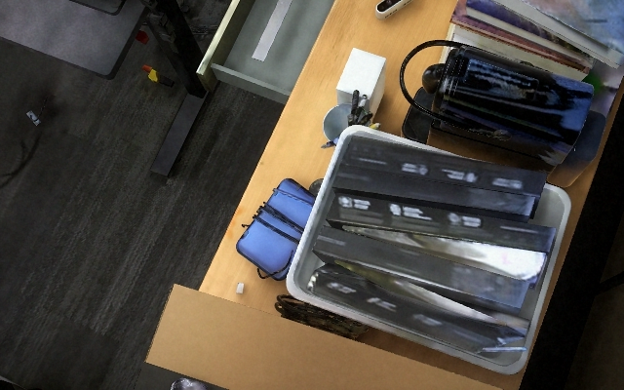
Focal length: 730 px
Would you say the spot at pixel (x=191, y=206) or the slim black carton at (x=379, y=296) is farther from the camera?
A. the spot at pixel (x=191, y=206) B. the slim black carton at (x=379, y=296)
A.
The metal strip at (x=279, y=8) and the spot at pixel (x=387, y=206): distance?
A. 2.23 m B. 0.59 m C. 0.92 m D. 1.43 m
B.
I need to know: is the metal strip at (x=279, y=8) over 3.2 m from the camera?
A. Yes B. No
B.
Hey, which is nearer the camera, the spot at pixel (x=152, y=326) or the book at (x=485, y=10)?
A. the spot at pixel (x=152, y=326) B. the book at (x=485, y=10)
B.
